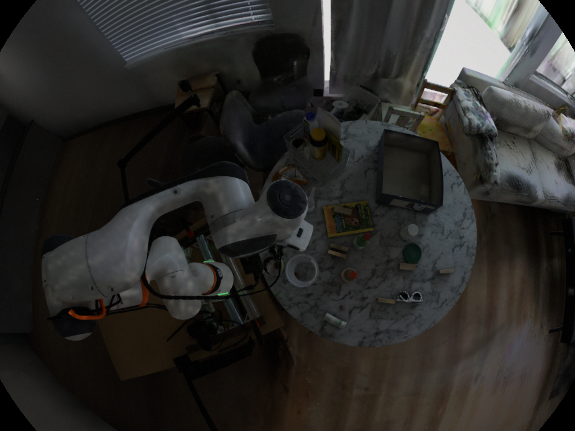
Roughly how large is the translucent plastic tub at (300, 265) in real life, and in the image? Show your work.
Actual size ≈ 11.5 cm
Edge pixels: (302, 254), (302, 287)
Size in pixels = 287 - 254 = 33 px
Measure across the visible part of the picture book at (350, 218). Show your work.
Actual size ≈ 19.1 cm
Edge pixels: (325, 222), (370, 215)
Size in pixels = √((370 - 325)² + (222 - 215)²) = 46 px
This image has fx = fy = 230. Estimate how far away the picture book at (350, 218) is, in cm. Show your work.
Depth = focal length · actual size / size in pixels = 230 · 19.1 / 46 = 95.5 cm
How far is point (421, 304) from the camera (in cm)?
78.4
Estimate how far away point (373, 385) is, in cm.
130.5
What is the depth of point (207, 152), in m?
1.437
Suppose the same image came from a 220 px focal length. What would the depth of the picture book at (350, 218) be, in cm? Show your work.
Depth = focal length · actual size / size in pixels = 220 · 19.1 / 46 = 91.3 cm
